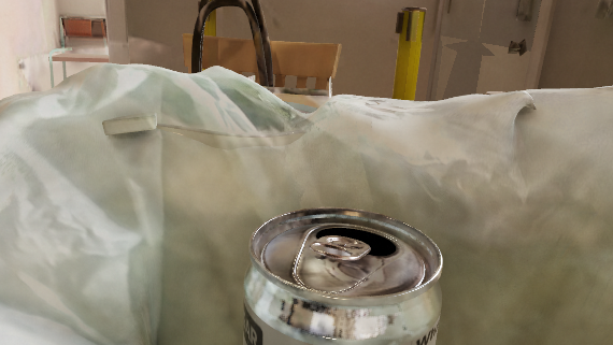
The tote bag at (x=256, y=23) appears at a camera distance of 102.0cm.
In camera coordinates, the spot at (x=19, y=215) has a depth of 16.3cm.
Comparing how far the pale green container at (x=125, y=123) and the silver can at (x=340, y=327) are from the camera, the farther is the pale green container.
Relative to the camera, the spot at (x=435, y=307) sits at a depth of 13.0cm.
The depth of the spot at (x=473, y=115) is 19.9cm.
Measured from the camera, the spot at (x=499, y=304) is 20.4cm away.
Measured from the camera, the spot at (x=529, y=129) is 20.0cm away.
Relative to the camera, the spot at (x=146, y=215) sits at a depth of 19.5cm.
